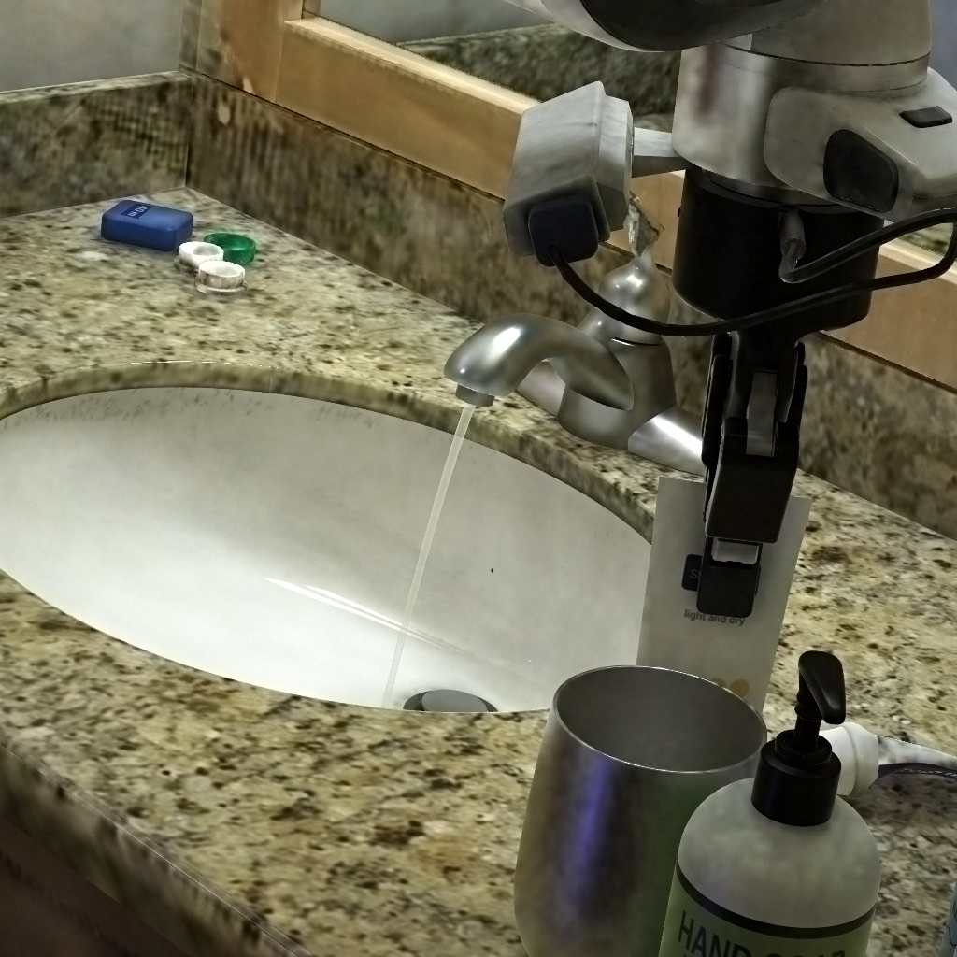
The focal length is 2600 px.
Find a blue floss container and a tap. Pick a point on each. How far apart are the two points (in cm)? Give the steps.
Blue floss container: at (128, 215), depth ~ 165.8 cm
Tap: at (596, 389), depth ~ 143.1 cm
Difference in the image plane ~ 31.1 cm
Depth difference = 165.8 - 143.1 = 22.7 cm
Distance = sqrt(difference in the image plane**2 + depth difference**2) = sqrt(31.1**2 + 22.7**2) = 38.5 cm
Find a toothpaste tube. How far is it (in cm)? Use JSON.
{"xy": [875, 758], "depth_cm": 110.5}
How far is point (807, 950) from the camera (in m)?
0.84
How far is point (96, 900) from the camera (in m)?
1.11
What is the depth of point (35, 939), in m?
1.15
